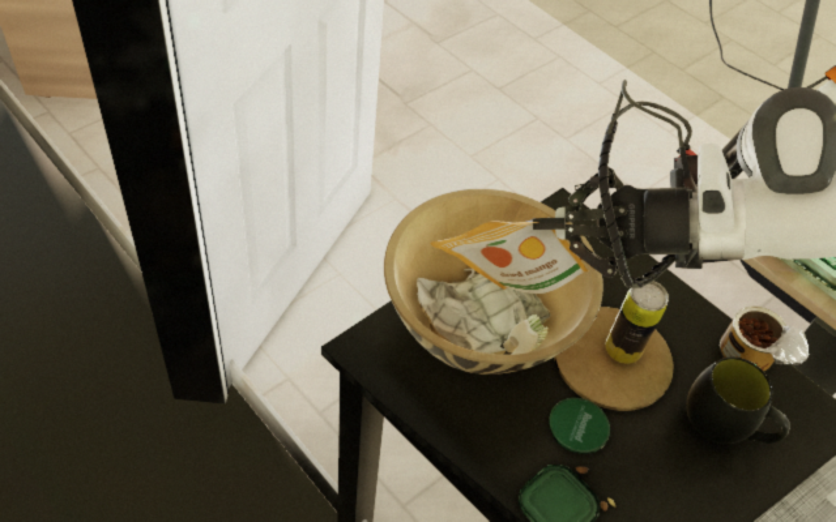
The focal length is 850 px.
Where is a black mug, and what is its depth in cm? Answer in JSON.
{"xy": [729, 410], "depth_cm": 114.8}
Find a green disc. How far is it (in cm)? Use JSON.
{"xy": [589, 428], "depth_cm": 122.4}
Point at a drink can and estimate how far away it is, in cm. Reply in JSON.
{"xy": [652, 298], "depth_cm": 120.0}
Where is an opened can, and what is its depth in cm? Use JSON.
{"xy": [793, 341], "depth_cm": 127.3}
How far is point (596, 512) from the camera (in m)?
1.148
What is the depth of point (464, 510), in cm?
191.4
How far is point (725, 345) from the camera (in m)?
1.318
